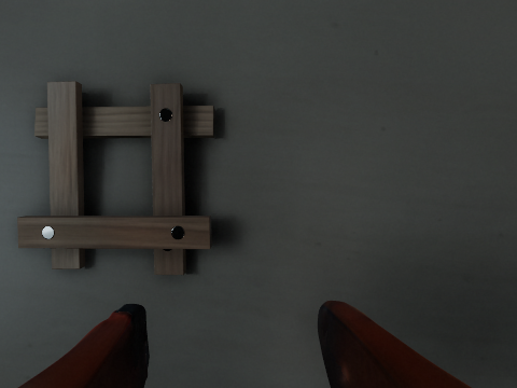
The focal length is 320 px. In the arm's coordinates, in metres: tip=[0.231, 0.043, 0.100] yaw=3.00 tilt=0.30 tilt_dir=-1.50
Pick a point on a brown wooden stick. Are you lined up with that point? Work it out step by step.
Brown wooden stick: pixel (117, 231)
Where the gripper would land: (244, 270)
Gap right in the image ≈ -0.069 m
Gap up in the image ≈ 0.023 m
Image right, in the arm's axes = (cos(yaw), sin(yaw)) = (cos(3.00), sin(3.00)) = (-0.990, 0.141)
Image up, in the arm's axes = (-sin(yaw), cos(yaw)) = (-0.141, -0.990)
Move = gap right × image right + gap up × image up = -0.069 × (-0.990, 0.141) + 0.023 × (-0.141, -0.990) = (0.065, -0.032) m
Target = tip + move = (0.231, 0.043) + (0.065, -0.032) = (0.296, 0.011) m
Distance to move = √(0.065² + (-0.032)²) = 0.072 m
Lined up (within 0.02 m)? 0.072 ≥ 0.02, so no
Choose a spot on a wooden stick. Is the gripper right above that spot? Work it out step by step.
Wooden stick: pixel (164, 148)
Where the gripper would land: (244, 270)
Gap right in the image ≈ -0.044 m
Gap up in the image ≈ 0.070 m
Image right, in the arm's axes = (cos(yaw), sin(yaw)) = (cos(3.00), sin(3.00)) = (-0.990, 0.141)
Image up, in the arm's axes = (-sin(yaw), cos(yaw)) = (-0.141, -0.990)
Move = gap right × image right + gap up × image up = -0.044 × (-0.990, 0.141) + 0.070 × (-0.141, -0.990) = (0.034, -0.076) m
Target = tip + move = (0.231, 0.043) + (0.034, -0.076) = (0.265, -0.033) m
Distance to move = √(0.034² + (-0.076)²) = 0.083 m
Lined up (within 0.02 m)? 0.083 ≥ 0.02, so no
